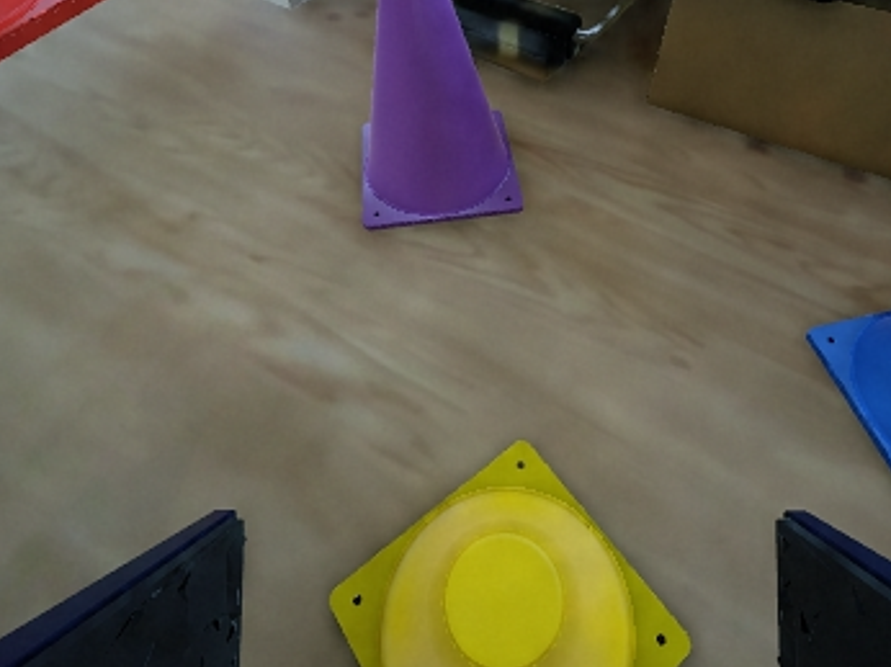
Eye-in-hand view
fingers to the yellow cone at (524, 580) forward along the approach axis (centimeters): 2.4
the purple cone at (421, 37) distance (gripper tips) (centimeters): 31.6
L/R offset from the gripper to the yellow cone at (524, 580) (centimeters; positive means right): 0.3
shift to point the fingers at the surface at (106, 300) (centimeters; positive means right and up): (-28.4, 6.0)
the surface at (833, 397) L-R distance from jaws (centimeters; positive means right): 20.3
